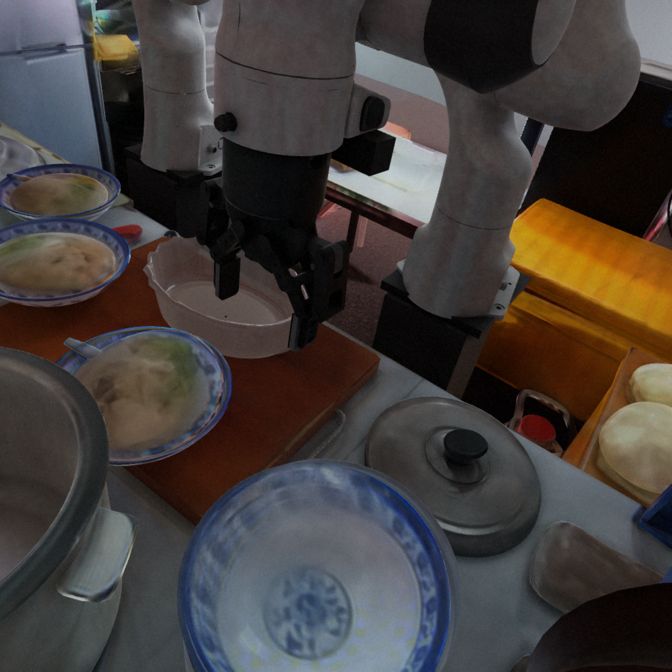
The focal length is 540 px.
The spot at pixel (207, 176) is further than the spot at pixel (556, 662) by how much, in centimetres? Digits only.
88.9
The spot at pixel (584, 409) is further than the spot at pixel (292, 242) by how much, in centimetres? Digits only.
72.2
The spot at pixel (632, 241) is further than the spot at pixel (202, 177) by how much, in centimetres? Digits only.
19.8
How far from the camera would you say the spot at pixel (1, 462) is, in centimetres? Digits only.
42.6
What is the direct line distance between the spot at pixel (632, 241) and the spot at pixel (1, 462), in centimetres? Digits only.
127.6
